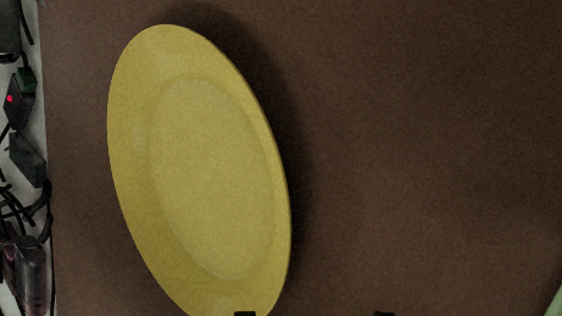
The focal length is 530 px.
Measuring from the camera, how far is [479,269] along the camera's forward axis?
0.207 meters

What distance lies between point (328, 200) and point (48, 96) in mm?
349

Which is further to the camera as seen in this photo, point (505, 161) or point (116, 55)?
point (116, 55)

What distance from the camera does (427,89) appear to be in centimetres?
20.8

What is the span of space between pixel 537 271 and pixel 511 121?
0.056 metres

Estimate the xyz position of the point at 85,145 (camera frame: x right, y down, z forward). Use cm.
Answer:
(-16.8, -1.0, 46.4)

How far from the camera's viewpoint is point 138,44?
1.063 feet

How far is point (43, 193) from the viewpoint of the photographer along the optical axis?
552 millimetres

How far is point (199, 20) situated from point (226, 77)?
0.049 m

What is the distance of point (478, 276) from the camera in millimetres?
208

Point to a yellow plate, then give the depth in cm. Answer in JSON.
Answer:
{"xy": [195, 236], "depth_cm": 35.3}

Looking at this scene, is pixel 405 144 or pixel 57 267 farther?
pixel 57 267

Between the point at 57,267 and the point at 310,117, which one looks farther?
the point at 57,267

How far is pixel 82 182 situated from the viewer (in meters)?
0.489

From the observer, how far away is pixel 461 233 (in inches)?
8.25

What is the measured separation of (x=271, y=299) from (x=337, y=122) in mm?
103

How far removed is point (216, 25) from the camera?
0.971 ft

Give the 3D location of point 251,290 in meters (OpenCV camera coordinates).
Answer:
(-0.017, 0.077, 0.306)

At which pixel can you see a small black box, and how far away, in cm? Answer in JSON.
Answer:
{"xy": [18, 98], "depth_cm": 54.3}
